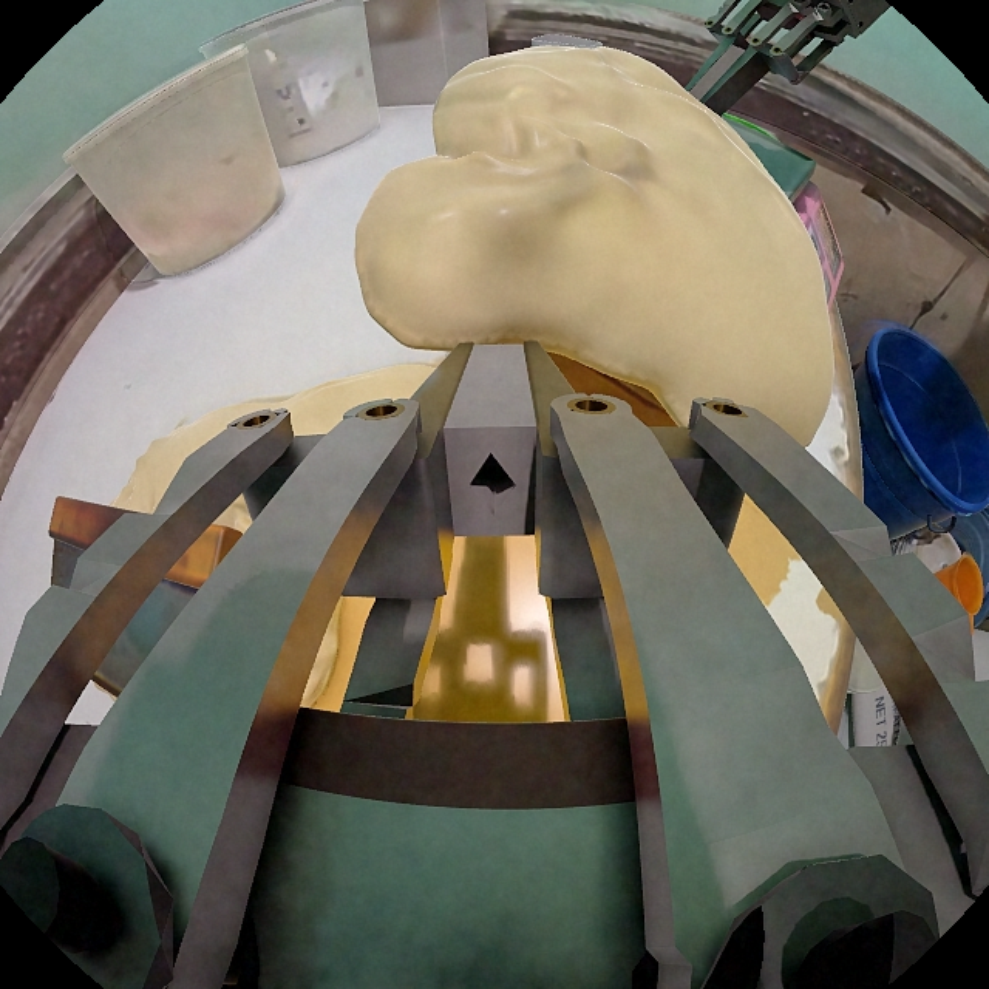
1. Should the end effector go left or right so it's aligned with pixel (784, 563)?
right
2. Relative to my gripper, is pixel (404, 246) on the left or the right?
left
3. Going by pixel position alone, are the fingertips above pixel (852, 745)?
yes
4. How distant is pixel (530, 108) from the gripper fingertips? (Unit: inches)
4.4 inches
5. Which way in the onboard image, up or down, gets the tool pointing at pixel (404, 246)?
up
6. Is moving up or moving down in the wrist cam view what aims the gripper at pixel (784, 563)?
down
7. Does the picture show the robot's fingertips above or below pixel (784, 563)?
above
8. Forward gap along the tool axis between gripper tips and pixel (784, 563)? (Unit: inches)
3.0 inches
